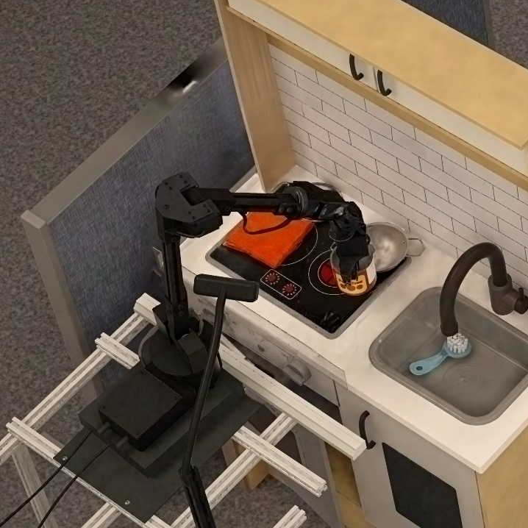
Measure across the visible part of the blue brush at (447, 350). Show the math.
Real span ≈ 10.0 cm
Edge pixels: (409, 367), (469, 341)
Span in the image = √((469 - 409)² + (367 - 341)²) = 65 px
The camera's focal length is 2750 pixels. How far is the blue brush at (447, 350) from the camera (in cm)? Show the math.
Distance from the camera = focal length × real span / span in the image = 2750 × 10.0 / 65 = 423.1 cm
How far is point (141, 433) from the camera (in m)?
4.02
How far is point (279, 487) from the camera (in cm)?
484.9
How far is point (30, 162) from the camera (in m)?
5.39
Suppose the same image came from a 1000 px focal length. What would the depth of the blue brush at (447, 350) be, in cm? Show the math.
Distance from the camera = focal length × real span / span in the image = 1000 × 10.0 / 65 = 153.8 cm
